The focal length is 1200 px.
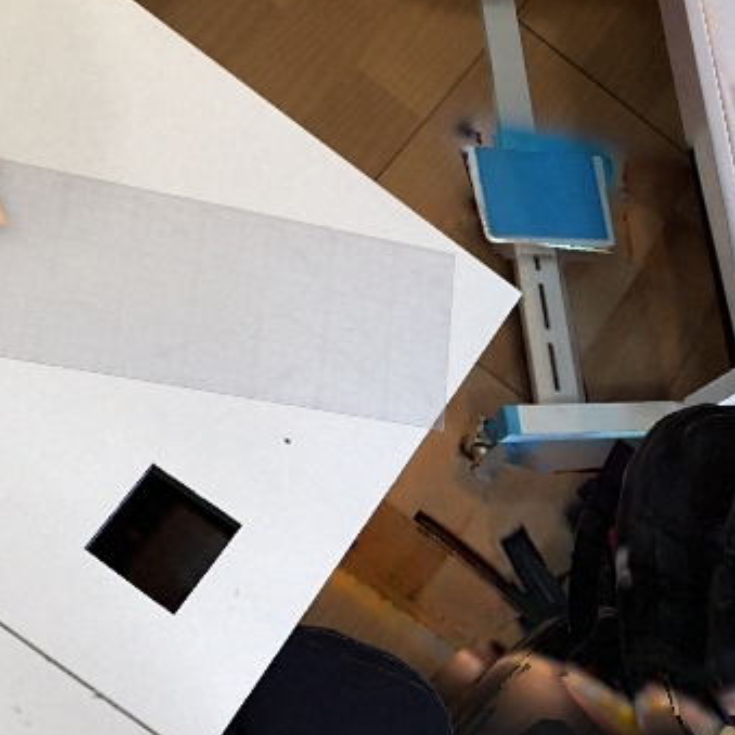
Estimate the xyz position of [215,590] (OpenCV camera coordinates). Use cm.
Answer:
(-10.4, 15.4, 82.9)

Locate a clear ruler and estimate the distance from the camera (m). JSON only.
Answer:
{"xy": [66, 250], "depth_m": 0.884}

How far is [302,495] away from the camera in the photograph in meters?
0.868

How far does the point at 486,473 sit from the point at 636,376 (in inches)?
12.94

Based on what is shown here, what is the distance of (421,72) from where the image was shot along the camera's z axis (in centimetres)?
205.3

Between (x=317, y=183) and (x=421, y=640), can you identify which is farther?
(x=421, y=640)

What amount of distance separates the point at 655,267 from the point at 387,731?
3.208 feet

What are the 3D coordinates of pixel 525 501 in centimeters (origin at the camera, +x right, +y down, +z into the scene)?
(24.5, 20.7, 183.0)

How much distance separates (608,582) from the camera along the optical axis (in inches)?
68.13

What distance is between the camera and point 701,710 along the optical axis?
141.7 centimetres

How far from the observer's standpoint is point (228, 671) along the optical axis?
32.01 inches

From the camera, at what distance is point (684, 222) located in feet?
6.871

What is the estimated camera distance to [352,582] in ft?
5.632

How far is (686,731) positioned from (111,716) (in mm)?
867

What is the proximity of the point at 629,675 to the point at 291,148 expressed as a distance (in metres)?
0.888

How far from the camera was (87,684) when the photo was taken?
0.788 m
